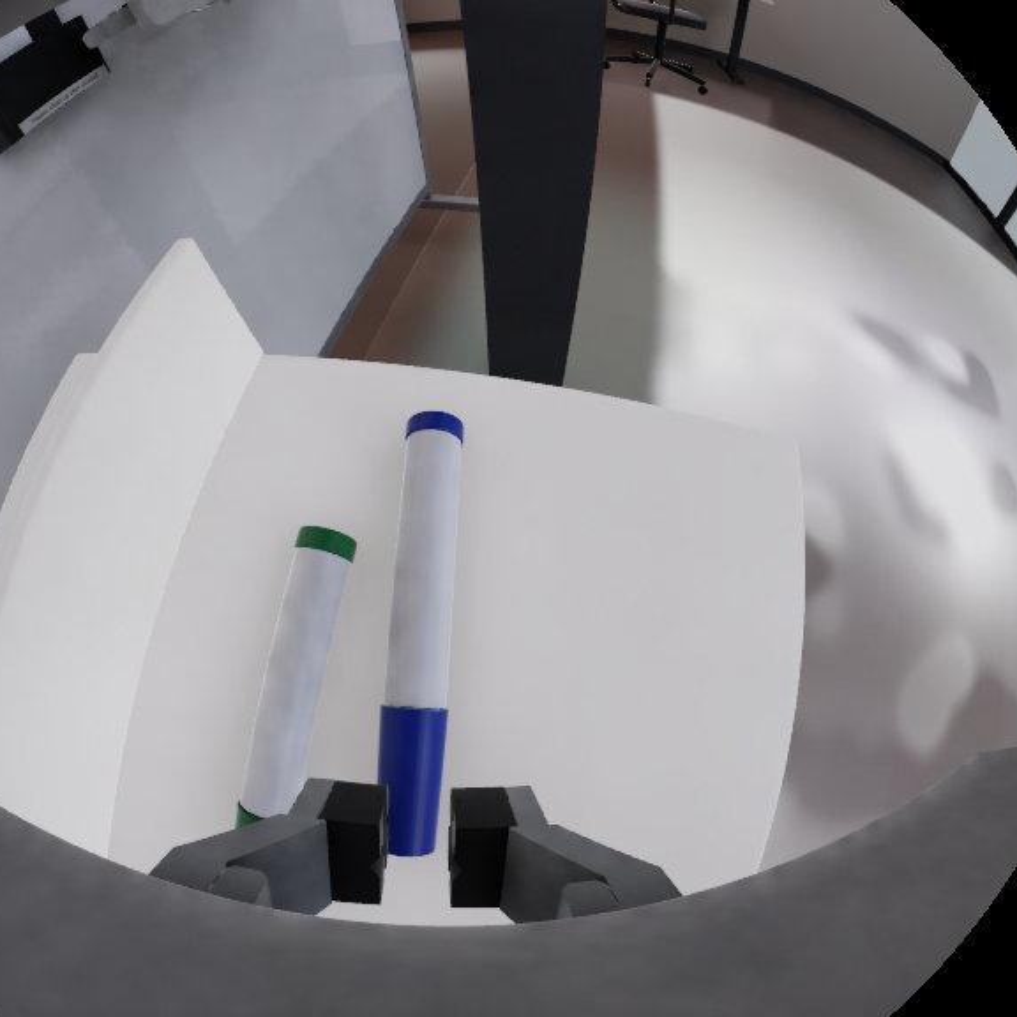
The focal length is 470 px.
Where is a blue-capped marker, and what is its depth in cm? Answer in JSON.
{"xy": [435, 447], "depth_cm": 14.0}
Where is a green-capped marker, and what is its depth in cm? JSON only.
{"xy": [325, 553], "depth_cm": 13.2}
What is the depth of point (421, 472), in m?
0.137
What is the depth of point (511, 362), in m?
0.807
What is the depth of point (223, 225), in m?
0.494
